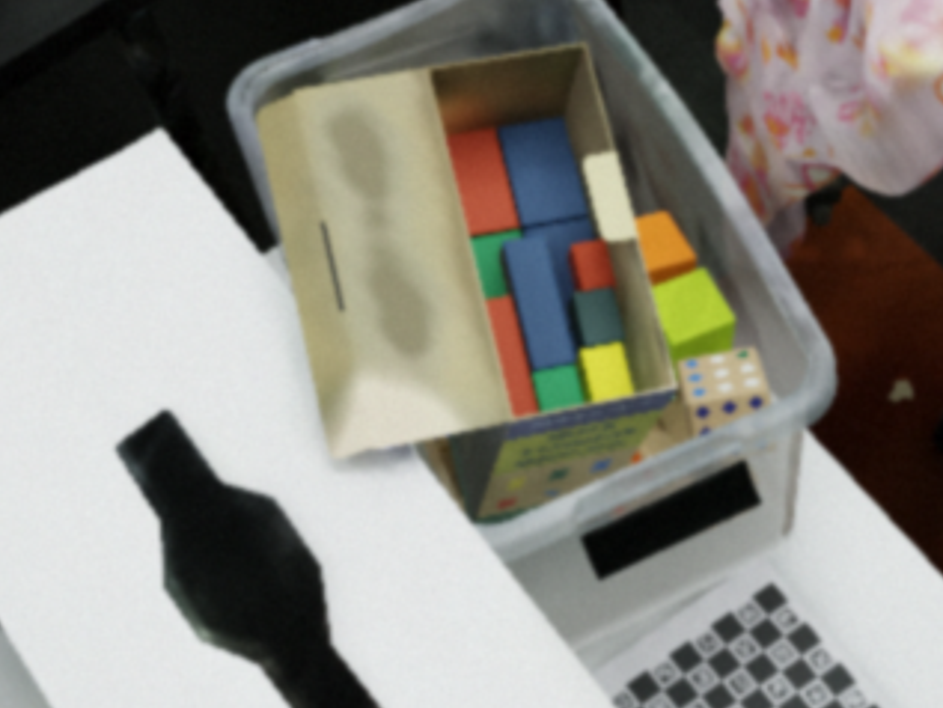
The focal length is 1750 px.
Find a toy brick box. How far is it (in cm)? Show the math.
Position in the image: (379, 132)
Edges: (300, 328), (642, 253)
Span in pixels = √((642 − 300)² + (328 − 253)²) = 350 px
True span ≈ 20.2 cm
Depth = focal length × true span ÷ span in pixels = 1750 × 20.2 ÷ 350 = 101.0 cm
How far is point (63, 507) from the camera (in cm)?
96.3
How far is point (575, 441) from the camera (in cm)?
105.5
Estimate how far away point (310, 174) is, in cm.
99.2
